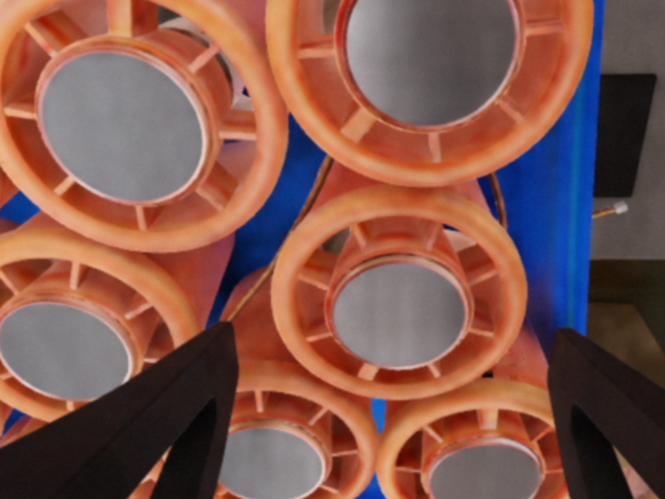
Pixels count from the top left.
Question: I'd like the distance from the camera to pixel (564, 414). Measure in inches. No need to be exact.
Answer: I'd estimate 4 inches.

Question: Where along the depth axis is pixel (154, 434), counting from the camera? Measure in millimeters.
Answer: It's 81 millimeters away.

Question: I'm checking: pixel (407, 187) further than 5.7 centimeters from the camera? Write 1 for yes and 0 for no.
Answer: 1

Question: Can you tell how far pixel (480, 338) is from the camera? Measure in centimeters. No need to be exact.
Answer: That's 14 centimeters.

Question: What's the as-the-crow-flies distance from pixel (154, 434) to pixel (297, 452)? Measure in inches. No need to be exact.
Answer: roughly 3 inches

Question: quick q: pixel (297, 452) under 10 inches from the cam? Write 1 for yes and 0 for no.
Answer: 1

